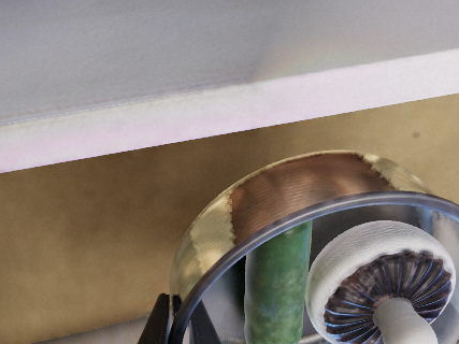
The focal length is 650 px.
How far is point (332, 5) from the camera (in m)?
0.183
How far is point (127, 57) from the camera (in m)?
0.163
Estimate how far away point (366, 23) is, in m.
0.172
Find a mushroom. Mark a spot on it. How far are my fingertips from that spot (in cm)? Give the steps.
Where the fingertips would meet: pixel (181, 312), depth: about 18.8 cm
Mushroom: pixel (372, 305), depth: about 18.4 cm
Forward = object depth - fingertip depth = 18.4 - 18.8 = -0.4 cm
Right of the fingertips: about 5.4 cm
Down from the fingertips: about -0.3 cm
Straight-line distance = sqrt(forward^2 + right^2 + down^2) = sqrt((-0.4)^2 + 5.4^2 + (-0.3)^2) = 5.4 cm
